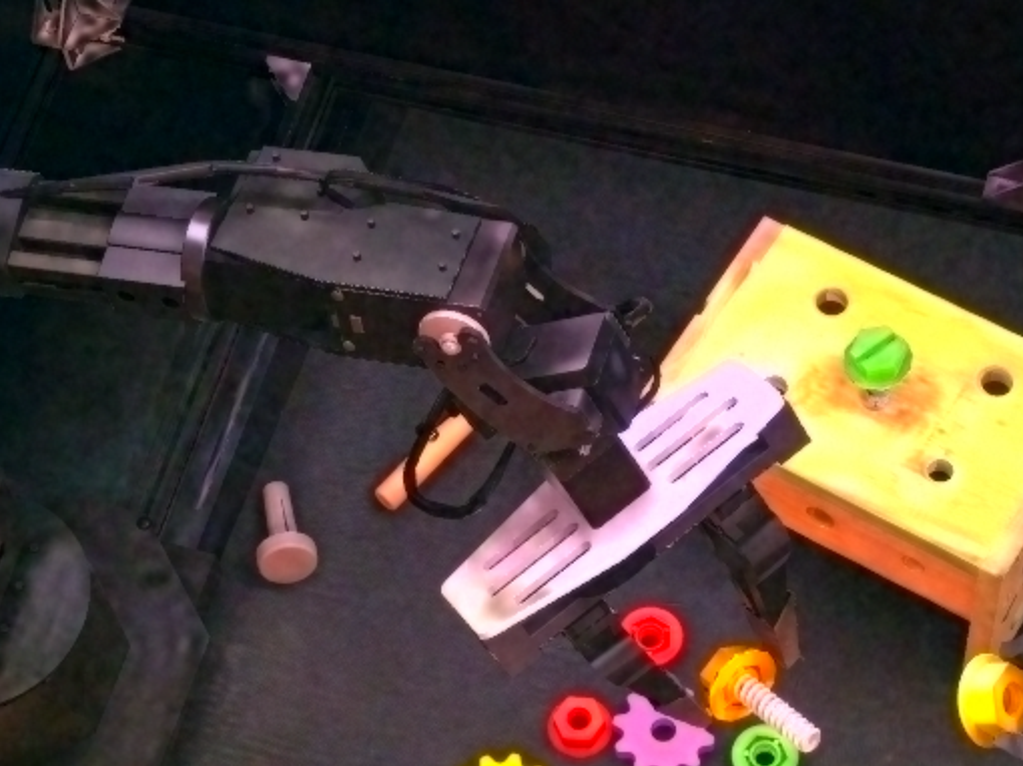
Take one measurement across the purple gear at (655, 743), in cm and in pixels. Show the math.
Physical size: about 5.1 cm
Endpoints: (612, 723), (699, 764)
Size in the image = sqrt((699 - 612)^2 + (764 - 723)^2) = 96 px
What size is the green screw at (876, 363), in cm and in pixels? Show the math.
Physical size: about 3.1 cm
Endpoints: (858, 386), (900, 336)
Size in the image = sqrt((900 - 858)^2 + (386 - 336)^2) = 65 px
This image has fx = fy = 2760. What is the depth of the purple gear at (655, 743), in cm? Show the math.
Depth = focal length * physical size / size in the image = 2760 * 5.1 / 96 = 146.6 cm
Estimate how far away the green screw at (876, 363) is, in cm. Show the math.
Depth = focal length * physical size / size in the image = 2760 * 3.1 / 65 = 131.6 cm
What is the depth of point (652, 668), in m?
1.09
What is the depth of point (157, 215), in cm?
102.7
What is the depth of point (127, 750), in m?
1.43
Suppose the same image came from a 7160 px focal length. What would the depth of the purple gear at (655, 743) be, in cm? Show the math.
Depth = focal length * physical size / size in the image = 7160 * 5.1 / 96 = 380.4 cm
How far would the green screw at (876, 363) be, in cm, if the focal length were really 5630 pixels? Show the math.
Depth = focal length * physical size / size in the image = 5630 * 3.1 / 65 = 268.5 cm
